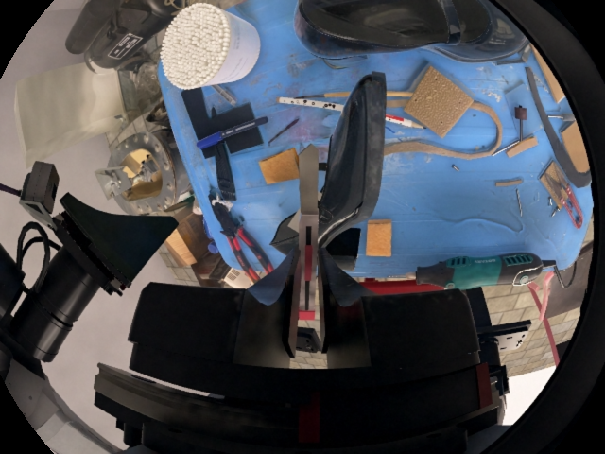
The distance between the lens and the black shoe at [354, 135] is 0.170 m.
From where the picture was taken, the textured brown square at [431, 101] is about 0.189 m away.
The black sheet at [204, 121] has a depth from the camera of 0.297 m.
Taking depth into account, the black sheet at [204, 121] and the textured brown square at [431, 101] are 0.299 m apart.
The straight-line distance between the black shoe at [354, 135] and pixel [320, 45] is 0.075 m.
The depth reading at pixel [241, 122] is 0.281 m.
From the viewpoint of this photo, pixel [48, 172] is 0.114 m away.
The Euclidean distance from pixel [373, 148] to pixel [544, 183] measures 0.250 m.
